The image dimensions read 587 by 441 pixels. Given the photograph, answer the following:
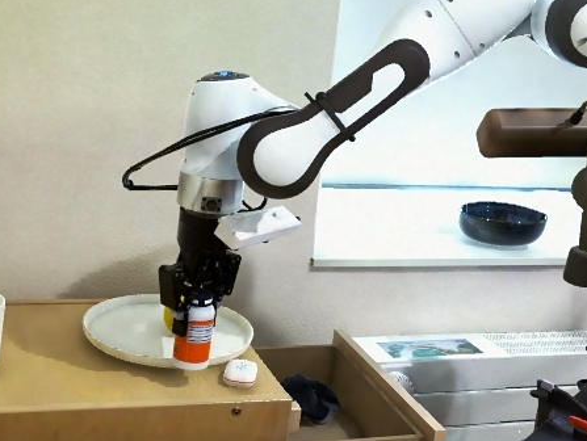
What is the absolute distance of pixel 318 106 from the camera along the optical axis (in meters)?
1.13

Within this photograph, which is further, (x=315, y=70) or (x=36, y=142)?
(x=315, y=70)

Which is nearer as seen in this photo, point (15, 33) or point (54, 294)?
point (15, 33)

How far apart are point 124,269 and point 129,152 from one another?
21.4 centimetres

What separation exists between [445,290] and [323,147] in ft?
3.02

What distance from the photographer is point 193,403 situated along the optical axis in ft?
4.25

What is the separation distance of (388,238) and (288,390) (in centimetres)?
52.7

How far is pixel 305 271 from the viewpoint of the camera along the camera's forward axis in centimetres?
186.1

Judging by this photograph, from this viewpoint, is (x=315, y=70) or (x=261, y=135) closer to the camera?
(x=261, y=135)

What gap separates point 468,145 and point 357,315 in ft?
1.97

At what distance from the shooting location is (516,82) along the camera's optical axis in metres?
2.31

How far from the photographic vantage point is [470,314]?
2.03 meters

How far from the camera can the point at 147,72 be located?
1650 mm

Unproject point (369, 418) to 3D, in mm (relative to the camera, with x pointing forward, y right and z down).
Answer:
(1634, 125, 327)

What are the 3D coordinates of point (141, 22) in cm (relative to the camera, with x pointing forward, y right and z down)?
(162.2, -25.8, -33.5)

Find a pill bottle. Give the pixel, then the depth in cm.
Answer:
(197, 337), 130.7 cm

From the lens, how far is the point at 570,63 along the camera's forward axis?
114.5 centimetres

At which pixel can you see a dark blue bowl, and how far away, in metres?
[512,223], 2.015 metres

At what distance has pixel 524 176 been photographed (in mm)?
2389
